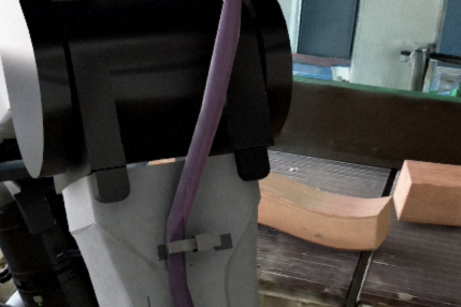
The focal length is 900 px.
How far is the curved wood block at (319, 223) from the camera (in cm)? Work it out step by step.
Actual span ≈ 5.8 cm
Edges: (316, 243), (326, 192)
Apparent span = sqrt((326 - 316)^2 + (243 - 192)^2) = 52 px
Distance = focal length * actual span / apparent span = 900 * 5.8 / 52 = 100.4 cm
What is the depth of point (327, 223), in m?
0.924
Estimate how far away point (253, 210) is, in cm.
31.0
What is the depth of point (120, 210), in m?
0.297
